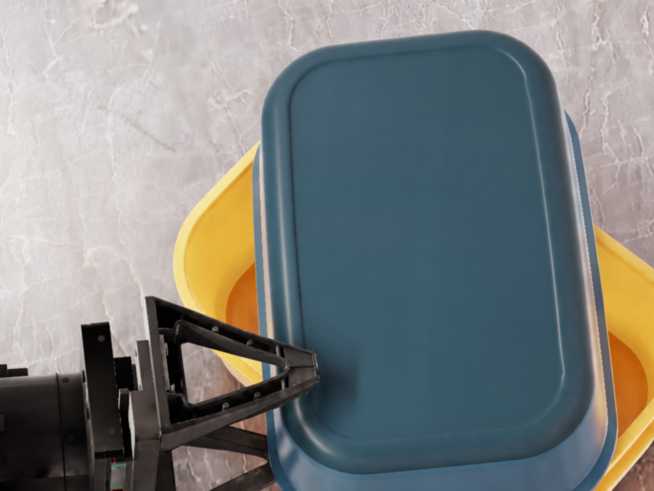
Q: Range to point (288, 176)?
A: 1.105 meters
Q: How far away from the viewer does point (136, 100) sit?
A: 1.318 meters
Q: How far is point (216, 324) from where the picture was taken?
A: 1.039 meters
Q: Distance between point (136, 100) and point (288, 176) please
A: 0.235 meters
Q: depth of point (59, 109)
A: 1.320 meters
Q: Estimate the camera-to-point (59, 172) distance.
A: 1.302 meters
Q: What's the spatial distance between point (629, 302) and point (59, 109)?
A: 0.350 meters
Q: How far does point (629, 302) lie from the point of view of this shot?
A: 1.170 meters
